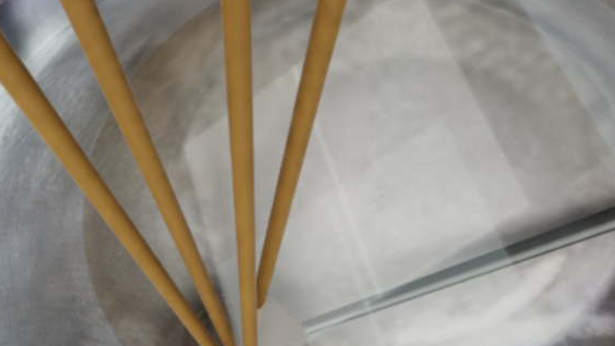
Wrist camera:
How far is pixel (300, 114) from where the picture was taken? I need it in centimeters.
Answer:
21.1 centimeters.
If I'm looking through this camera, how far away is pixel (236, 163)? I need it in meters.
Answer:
0.217 meters.
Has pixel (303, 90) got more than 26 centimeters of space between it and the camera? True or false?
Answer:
False.
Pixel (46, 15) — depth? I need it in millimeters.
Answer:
184 millimeters.
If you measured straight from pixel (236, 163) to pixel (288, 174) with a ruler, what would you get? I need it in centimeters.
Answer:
1.7 centimeters.
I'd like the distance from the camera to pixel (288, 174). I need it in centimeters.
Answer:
22.9 centimeters.
